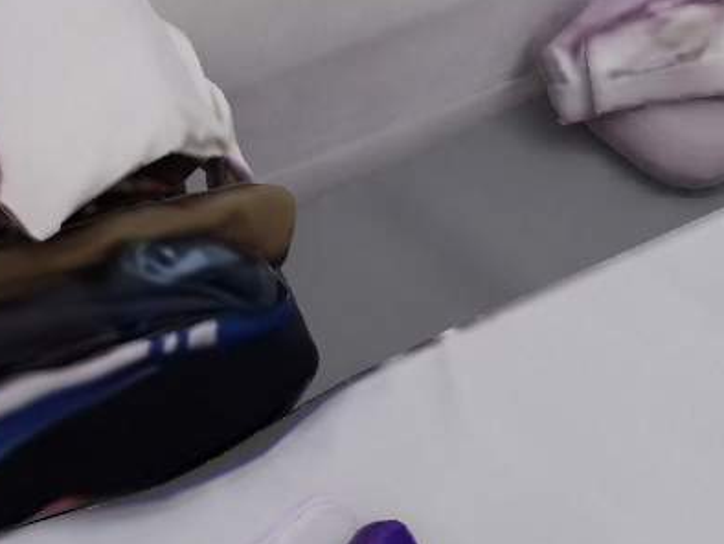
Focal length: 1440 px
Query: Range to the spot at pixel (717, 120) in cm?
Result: About 180 cm.
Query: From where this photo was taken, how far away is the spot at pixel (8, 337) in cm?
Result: About 99 cm.
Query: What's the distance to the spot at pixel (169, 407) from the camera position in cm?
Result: About 101 cm.
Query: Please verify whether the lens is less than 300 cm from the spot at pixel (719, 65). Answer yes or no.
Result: Yes.
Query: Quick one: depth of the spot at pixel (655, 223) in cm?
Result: About 178 cm.
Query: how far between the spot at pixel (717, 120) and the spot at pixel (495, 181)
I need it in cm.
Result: About 29 cm.
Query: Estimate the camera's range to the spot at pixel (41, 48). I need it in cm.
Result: About 102 cm.
